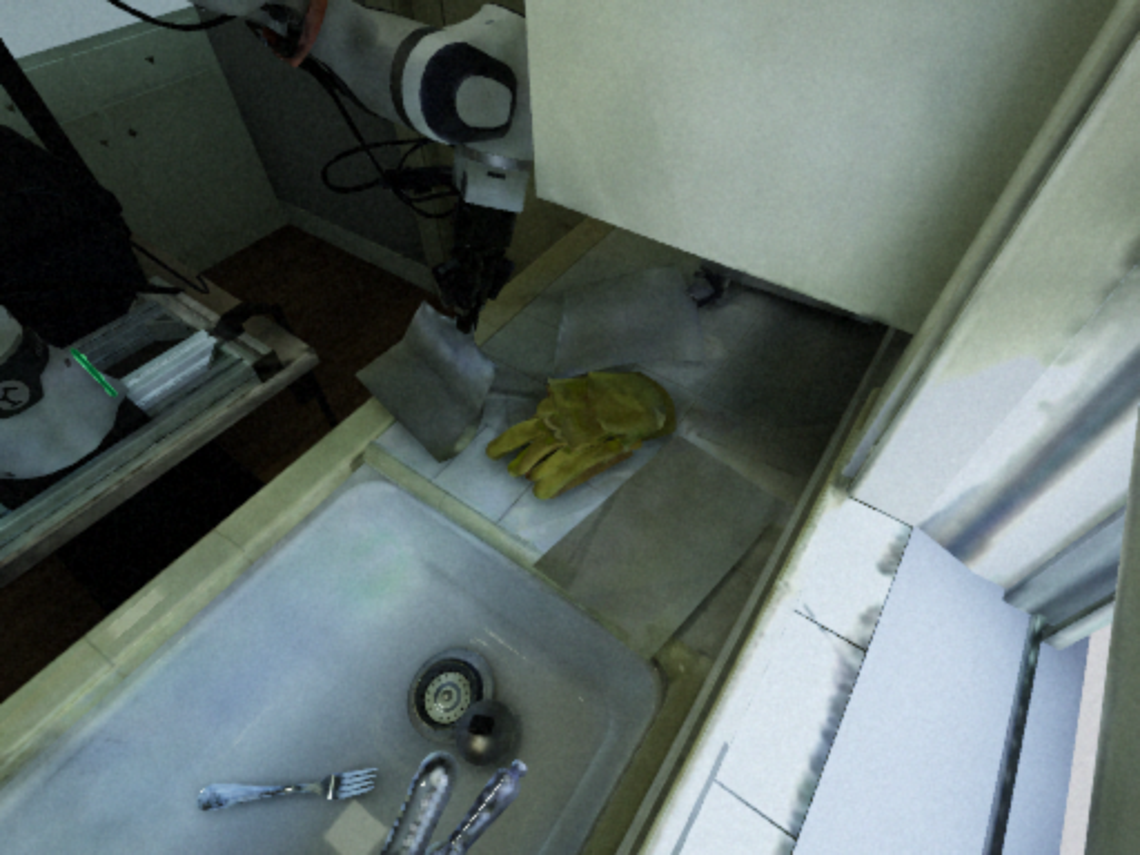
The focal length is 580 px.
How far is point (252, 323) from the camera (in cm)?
92.1
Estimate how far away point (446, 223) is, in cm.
213.7
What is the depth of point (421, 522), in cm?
77.4
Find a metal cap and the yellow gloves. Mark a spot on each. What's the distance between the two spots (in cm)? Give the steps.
Metal cap: pixel (475, 738), depth ≈ 70.5 cm
Yellow gloves: pixel (622, 406), depth ≈ 75.8 cm
Difference across the image ≈ 44.2 cm
Depth difference = 75.8 − 70.5 = 5.3 cm
Total distance = √(difference across the image² + depth difference²) = √(44.2² + 5.3²) = 44.5 cm
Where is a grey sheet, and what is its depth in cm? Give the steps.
Location: (655, 539)
Edges: (612, 493), (716, 585)
Apparent span = √((716 − 612)² + (585 − 493)²) = 139 px
True span ≈ 16.4 cm
Distance from the camera = focal length × true span / apparent span = 580 × 16.4 / 139 = 68.4 cm
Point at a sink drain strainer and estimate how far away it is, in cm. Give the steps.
Location: (457, 691)
Edges: (414, 695), (475, 695)
Apparent span = 475 − 414 = 61 px
True span ≈ 8.0 cm
Distance from the camera = focal length × true span / apparent span = 580 × 8.0 / 61 = 76.1 cm
